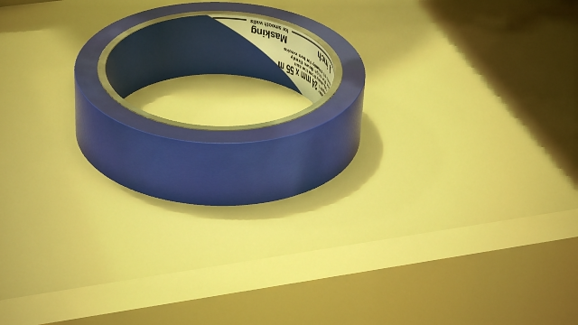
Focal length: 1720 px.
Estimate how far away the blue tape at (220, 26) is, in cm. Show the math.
True size ≈ 9.3 cm
Opposite edges: (75, 103), (362, 103)
Apparent size = 362 − 75 = 287 px
Depth = focal length × true size / apparent size = 1720 × 9.3 / 287 = 55.7 cm
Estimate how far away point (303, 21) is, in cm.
60.2
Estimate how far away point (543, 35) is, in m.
0.653
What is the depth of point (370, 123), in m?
0.591
